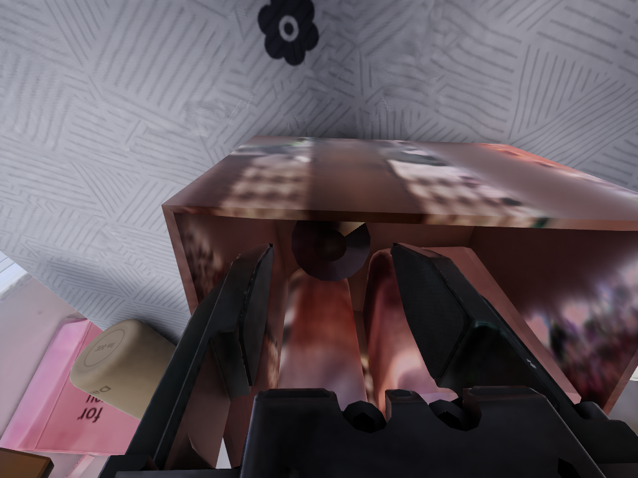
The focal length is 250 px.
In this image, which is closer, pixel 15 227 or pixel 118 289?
pixel 15 227

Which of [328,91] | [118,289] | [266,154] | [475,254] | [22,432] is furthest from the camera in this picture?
[22,432]

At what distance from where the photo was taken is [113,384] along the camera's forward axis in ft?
0.795

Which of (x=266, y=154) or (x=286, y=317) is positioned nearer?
(x=266, y=154)

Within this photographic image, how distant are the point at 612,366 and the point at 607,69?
16.1 centimetres

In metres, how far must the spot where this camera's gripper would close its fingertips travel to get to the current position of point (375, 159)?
0.052

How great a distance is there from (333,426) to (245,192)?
77 mm

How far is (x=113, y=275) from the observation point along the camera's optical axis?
249 millimetres

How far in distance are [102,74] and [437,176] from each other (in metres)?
0.196

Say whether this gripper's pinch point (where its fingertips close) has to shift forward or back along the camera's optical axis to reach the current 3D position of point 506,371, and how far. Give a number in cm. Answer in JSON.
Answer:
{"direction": "back", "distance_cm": 5.6}

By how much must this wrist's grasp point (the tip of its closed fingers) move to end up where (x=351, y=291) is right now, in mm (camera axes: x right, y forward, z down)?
(25, 143, 50)

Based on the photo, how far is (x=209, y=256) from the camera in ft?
0.326

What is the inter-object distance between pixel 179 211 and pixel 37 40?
16.0cm

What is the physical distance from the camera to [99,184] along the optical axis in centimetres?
19.0

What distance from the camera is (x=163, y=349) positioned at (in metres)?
0.284

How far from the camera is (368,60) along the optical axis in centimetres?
14.1

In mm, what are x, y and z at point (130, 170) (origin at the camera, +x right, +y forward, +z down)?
(-137, 182, -50)

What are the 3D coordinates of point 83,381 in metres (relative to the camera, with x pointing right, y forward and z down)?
(-0.220, 0.234, 0.133)

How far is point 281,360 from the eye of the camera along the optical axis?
171mm

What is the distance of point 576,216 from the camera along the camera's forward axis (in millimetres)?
82

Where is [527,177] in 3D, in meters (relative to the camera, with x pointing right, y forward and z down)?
(0.093, 0.112, -0.028)

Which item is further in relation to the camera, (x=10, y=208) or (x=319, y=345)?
(x=10, y=208)

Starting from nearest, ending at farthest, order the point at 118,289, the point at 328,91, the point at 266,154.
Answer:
the point at 266,154, the point at 328,91, the point at 118,289

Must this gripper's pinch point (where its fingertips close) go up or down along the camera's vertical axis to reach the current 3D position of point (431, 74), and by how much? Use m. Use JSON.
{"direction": "up", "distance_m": 0.099}

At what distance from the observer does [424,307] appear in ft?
0.261

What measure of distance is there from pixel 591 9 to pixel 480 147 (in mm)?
76

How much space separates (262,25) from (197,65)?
0.044m
